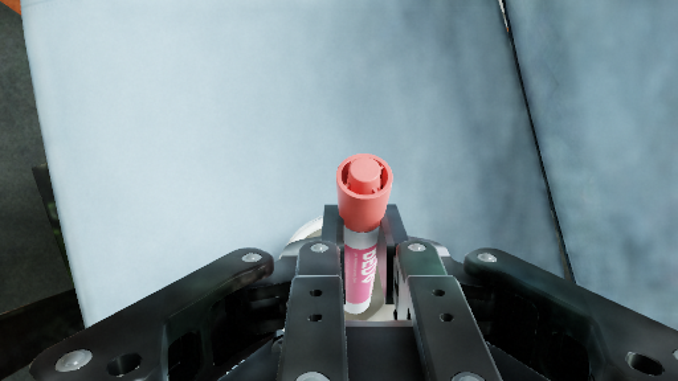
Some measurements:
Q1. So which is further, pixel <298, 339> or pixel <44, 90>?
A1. pixel <44, 90>

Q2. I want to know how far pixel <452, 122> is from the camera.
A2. 36.2 centimeters

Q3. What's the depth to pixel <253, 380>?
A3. 7.7 centimeters

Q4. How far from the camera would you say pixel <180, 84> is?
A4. 35.1 centimeters

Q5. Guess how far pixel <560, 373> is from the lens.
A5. 10.3 centimeters

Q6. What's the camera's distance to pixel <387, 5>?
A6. 35.7 centimeters

